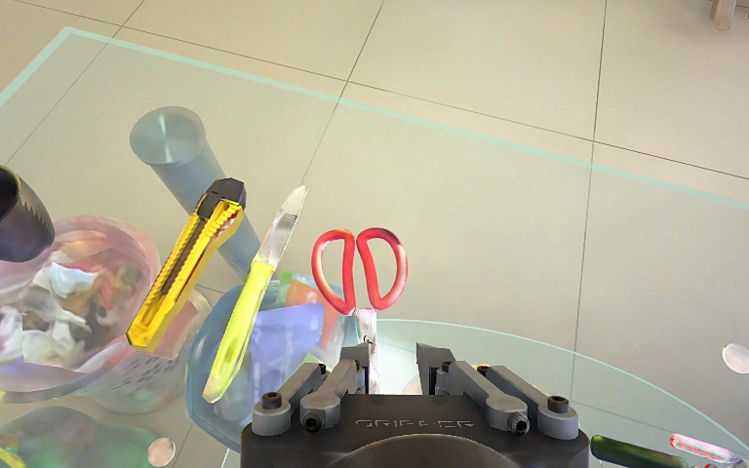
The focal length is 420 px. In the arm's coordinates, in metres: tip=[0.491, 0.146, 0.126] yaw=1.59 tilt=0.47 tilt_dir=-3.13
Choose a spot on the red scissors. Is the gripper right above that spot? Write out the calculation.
Red scissors: at (367, 325)
Spot straight below the gripper: (383, 370)
Error right in the picture ≈ -0.012 m
Error up in the picture ≈ 0.032 m
Picture right, in the arm's axes = (cos(yaw), sin(yaw)) = (cos(1.59), sin(1.59)) = (-0.019, 1.000)
Picture up, in the arm's axes = (-sin(yaw), cos(yaw)) = (-1.000, -0.019)
Move = error right × picture right + error up × picture up = -0.012 × (-0.019, 1.000) + 0.032 × (-1.000, -0.019) = (-0.032, -0.013) m
New position = tip + move = (0.491, 0.146) + (-0.032, -0.013) = (0.459, 0.133) m
Length of the move = √((-0.032)² + (-0.013)²) = 0.035 m
Lined up (within 0.02 m)? 0.035 ≥ 0.02, so no
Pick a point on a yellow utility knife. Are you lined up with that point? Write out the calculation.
Yellow utility knife: at (200, 242)
Spot straight below the gripper: (383, 370)
Error right in the picture ≈ -0.146 m
Error up in the picture ≈ 0.094 m
Picture right, in the arm's axes = (cos(yaw), sin(yaw)) = (cos(1.59), sin(1.59)) = (-0.019, 1.000)
Picture up, in the arm's axes = (-sin(yaw), cos(yaw)) = (-1.000, -0.019)
Move = error right × picture right + error up × picture up = -0.146 × (-0.019, 1.000) + 0.094 × (-1.000, -0.019) = (-0.091, -0.148) m
New position = tip + move = (0.491, 0.146) + (-0.091, -0.148) = (0.400, -0.002) m
Length of the move = √((-0.091)² + (-0.148)²) = 0.174 m
Lined up (within 0.02 m)? 0.174 ≥ 0.02, so no
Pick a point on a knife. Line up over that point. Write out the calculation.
Knife: at (232, 360)
Spot straight below the gripper: (383, 370)
Error right in the picture ≈ -0.108 m
Error up in the picture ≈ 0.004 m
Picture right, in the arm's axes = (cos(yaw), sin(yaw)) = (cos(1.59), sin(1.59)) = (-0.019, 1.000)
Picture up, in the arm's axes = (-sin(yaw), cos(yaw)) = (-1.000, -0.019)
Move = error right × picture right + error up × picture up = -0.108 × (-0.019, 1.000) + 0.004 × (-1.000, -0.019) = (-0.002, -0.108) m
New position = tip + move = (0.491, 0.146) + (-0.002, -0.108) = (0.489, 0.038) m
Length of the move = √((-0.002)² + (-0.108)²) = 0.108 m
Already lined up (within 0.02 m)? 0.108 ≥ 0.02, so no
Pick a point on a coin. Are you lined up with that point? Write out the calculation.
Coin: at (165, 448)
Spot straight below the gripper: (383, 370)
Error right in the picture ≈ -0.146 m
Error up in the picture ≈ -0.053 m
Picture right, in the arm's axes = (cos(yaw), sin(yaw)) = (cos(1.59), sin(1.59)) = (-0.019, 1.000)
Picture up, in the arm's axes = (-sin(yaw), cos(yaw)) = (-1.000, -0.019)
Move = error right × picture right + error up × picture up = -0.146 × (-0.019, 1.000) + (-0.053) × (-1.000, -0.019) = (0.056, -0.145) m
New position = tip + move = (0.491, 0.146) + (0.056, -0.145) = (0.547, 0.001) m
Length of the move = √(0.056² + (-0.145)²) = 0.155 m
Lined up (within 0.02 m)? 0.155 ≥ 0.02, so no
